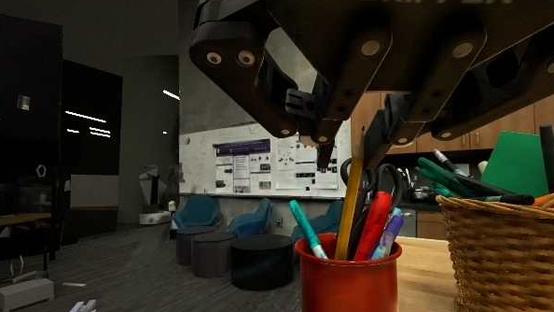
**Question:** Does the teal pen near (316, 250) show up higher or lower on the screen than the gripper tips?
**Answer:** lower

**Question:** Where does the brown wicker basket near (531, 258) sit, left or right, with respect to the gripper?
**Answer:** right

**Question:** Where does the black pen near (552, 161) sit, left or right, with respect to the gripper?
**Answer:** right

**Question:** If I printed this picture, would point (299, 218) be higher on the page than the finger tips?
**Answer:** no

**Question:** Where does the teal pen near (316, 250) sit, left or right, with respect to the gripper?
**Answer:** left

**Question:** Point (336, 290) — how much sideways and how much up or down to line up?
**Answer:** left 0.3 cm, down 8.3 cm

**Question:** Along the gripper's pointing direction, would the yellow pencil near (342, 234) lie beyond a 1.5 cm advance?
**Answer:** yes

